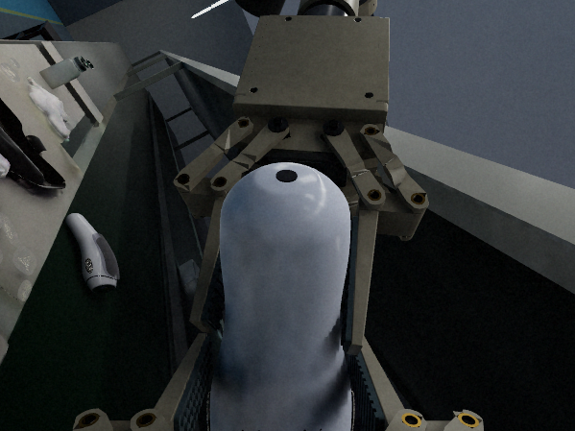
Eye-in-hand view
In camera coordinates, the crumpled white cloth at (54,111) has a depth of 95.1 cm.
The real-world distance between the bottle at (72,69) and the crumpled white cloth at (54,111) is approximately 22.0 cm.
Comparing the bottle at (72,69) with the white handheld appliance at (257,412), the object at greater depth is the bottle.
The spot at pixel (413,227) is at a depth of 16.7 cm.
